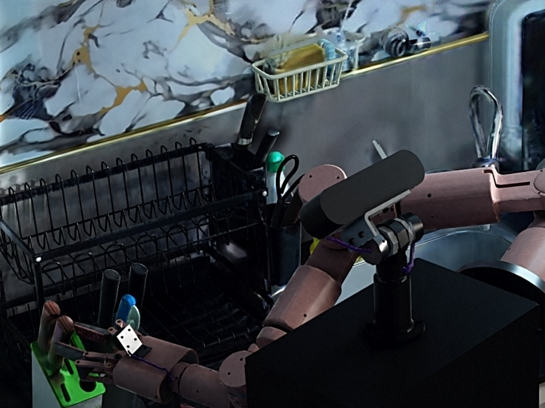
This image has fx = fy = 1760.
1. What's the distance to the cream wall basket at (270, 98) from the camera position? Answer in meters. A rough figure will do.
3.0 meters
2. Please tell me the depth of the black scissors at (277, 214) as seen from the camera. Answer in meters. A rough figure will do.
2.9 meters
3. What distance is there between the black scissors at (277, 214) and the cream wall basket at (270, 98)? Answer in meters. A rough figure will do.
0.2 meters
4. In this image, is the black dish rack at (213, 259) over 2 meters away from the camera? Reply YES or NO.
YES
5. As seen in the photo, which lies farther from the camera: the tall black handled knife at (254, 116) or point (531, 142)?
point (531, 142)
